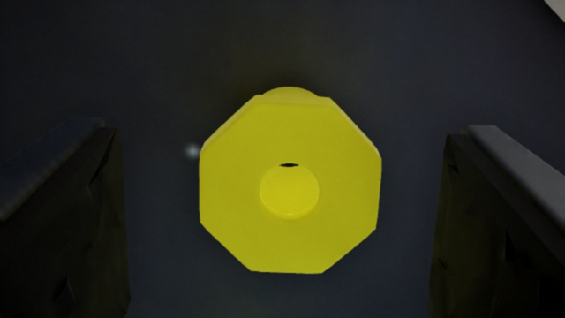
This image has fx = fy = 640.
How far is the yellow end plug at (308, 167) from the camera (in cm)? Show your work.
True span ≈ 2.3 cm
Endpoints: (223, 246), (355, 124)
Span in pixels = √((355 - 223)² + (246 - 124)²) = 180 px
Distance from the camera = focal length × true span / span in pixels = 640 × 2.3 / 180 = 8.2 cm
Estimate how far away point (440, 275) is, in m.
0.076
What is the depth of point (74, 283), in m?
0.059
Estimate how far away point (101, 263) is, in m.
0.068
